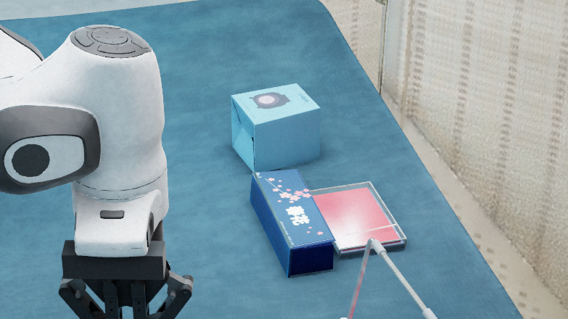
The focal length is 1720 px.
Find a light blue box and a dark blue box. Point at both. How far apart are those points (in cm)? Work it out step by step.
Light blue box: at (270, 135), depth ~ 200.4 cm
Dark blue box: at (304, 220), depth ~ 186.7 cm
Gap across the image ~ 10.4 cm
Depth gap = 200.4 - 186.7 = 13.7 cm
Distance = sqrt(gap across the image**2 + depth gap**2) = sqrt(10.4**2 + 13.7**2) = 17.2 cm
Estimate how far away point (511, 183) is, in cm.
223.1
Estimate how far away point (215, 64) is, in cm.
226.6
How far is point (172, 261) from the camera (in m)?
1.872
